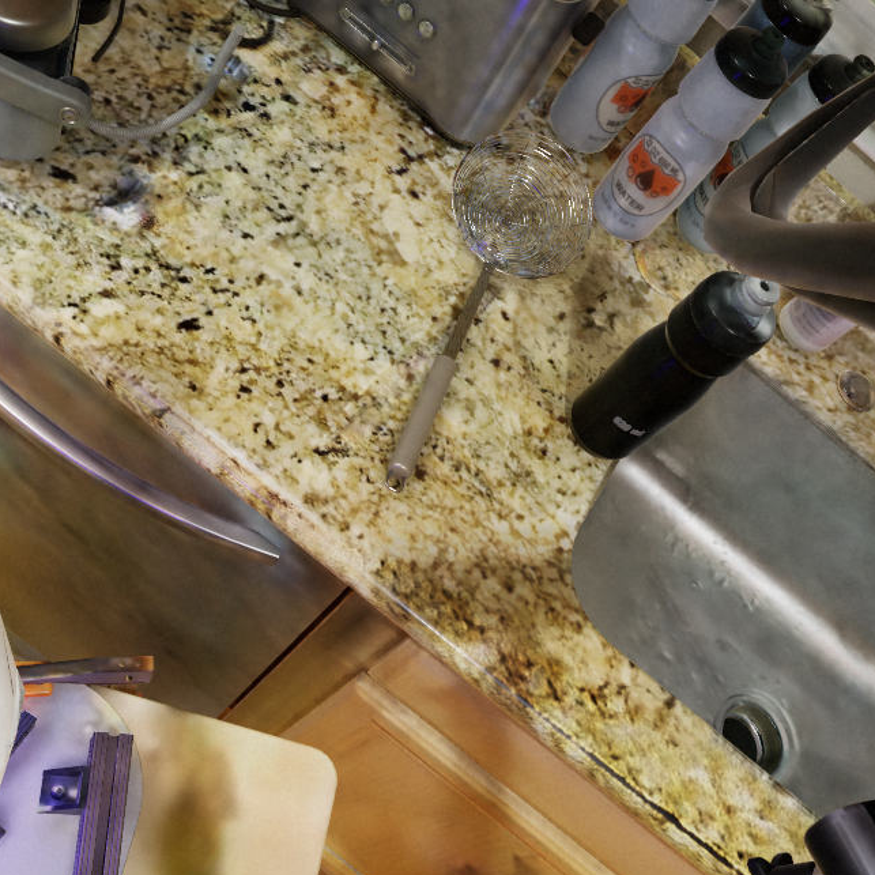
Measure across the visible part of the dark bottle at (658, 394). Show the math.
Physical size ≈ 7.0 cm
Edges: (622, 352), (678, 417)
Size in pixels = √((678 − 622)² + (417 − 352)²) = 86 px
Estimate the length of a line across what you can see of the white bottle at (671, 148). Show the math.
Physical size ≈ 7.3 cm
Edges: (645, 125), (704, 178)
Size in pixels = √((704 − 645)² + (178 − 125)²) = 79 px
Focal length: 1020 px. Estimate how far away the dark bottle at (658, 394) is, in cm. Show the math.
Depth = focal length × physical size / size in pixels = 1020 × 7.0 / 86 = 83.0 cm
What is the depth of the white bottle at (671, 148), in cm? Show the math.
Depth = focal length × physical size / size in pixels = 1020 × 7.3 / 79 = 94.3 cm
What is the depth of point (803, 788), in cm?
117.9
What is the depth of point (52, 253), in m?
0.77
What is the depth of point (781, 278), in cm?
6.6
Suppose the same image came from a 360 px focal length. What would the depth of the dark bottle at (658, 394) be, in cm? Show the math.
Depth = focal length × physical size / size in pixels = 360 × 7.0 / 86 = 29.3 cm
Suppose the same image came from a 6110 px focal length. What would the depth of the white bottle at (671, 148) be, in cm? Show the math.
Depth = focal length × physical size / size in pixels = 6110 × 7.3 / 79 = 564.6 cm
